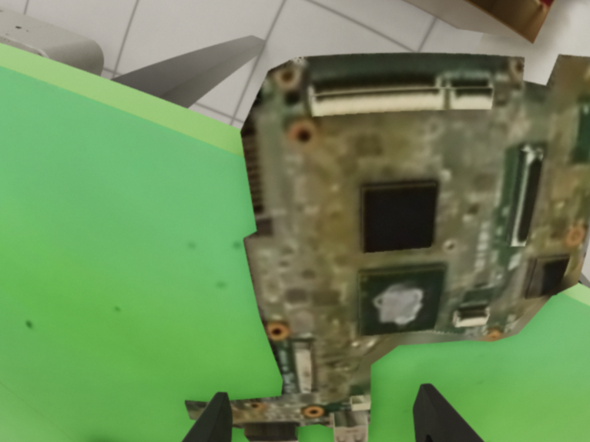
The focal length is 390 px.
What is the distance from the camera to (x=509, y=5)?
52.3 cm

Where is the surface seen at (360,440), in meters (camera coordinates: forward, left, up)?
(0.127, -0.024, -0.080)

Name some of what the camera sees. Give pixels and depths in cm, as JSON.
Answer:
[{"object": "laptop motherboard", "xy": [410, 197], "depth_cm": 8.6}]

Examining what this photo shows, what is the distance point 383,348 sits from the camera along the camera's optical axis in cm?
11.1

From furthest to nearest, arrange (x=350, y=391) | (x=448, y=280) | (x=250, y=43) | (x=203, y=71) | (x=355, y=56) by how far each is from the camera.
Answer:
(x=250, y=43), (x=203, y=71), (x=350, y=391), (x=448, y=280), (x=355, y=56)

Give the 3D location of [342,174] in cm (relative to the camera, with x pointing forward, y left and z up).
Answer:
(8.5, -1.0, 1.0)

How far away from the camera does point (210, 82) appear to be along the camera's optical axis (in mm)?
339

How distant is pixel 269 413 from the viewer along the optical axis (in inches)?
5.04

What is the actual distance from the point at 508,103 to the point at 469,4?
1.576 feet

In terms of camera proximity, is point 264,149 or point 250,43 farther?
point 250,43

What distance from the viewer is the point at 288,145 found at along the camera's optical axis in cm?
8.2

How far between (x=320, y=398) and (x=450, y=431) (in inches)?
2.09

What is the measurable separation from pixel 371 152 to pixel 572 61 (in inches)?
2.11

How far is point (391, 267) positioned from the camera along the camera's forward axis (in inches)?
3.80

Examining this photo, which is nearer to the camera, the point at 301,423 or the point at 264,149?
the point at 264,149

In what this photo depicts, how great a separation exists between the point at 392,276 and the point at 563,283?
0.06 m

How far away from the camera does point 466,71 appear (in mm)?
73

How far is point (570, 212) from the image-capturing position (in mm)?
88
